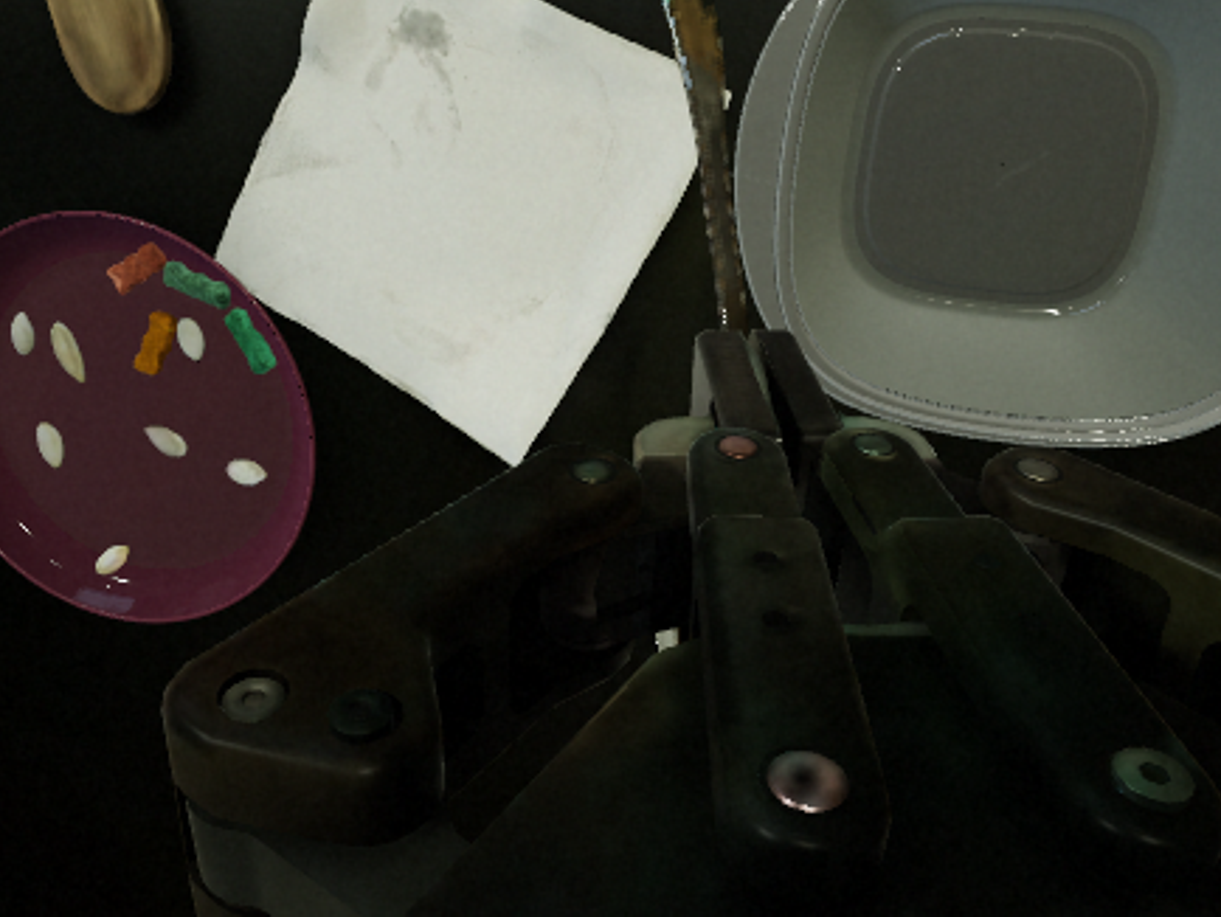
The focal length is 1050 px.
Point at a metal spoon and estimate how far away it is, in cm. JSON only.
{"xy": [704, 111], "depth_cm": 19.4}
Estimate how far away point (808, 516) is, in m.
0.137
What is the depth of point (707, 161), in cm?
18.9
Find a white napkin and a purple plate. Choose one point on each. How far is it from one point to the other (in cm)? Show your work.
White napkin: pixel (448, 206), depth: about 42.2 cm
Purple plate: pixel (201, 561), depth: about 48.7 cm
Gap in the image plane: about 19.7 cm
Depth gap = 48.7 - 42.2 = 6.5 cm
Distance = sqrt(gap in the image plane^2 + depth gap^2) = sqrt(19.7^2 + 6.5^2) = 20.7 cm
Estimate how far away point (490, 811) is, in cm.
49.9
